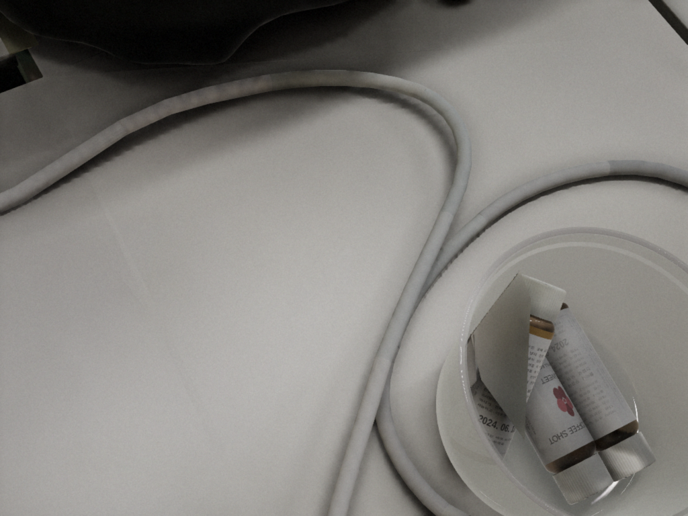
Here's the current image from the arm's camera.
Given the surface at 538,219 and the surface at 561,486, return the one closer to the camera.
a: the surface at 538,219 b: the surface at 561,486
b
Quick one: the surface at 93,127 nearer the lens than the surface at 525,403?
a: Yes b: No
b
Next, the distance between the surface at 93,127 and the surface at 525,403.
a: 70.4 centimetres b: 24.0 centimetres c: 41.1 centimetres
b
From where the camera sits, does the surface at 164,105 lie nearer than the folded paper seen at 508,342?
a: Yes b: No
b
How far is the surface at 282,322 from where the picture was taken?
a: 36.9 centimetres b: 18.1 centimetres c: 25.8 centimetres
a
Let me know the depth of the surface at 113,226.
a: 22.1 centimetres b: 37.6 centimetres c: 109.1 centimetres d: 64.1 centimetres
b
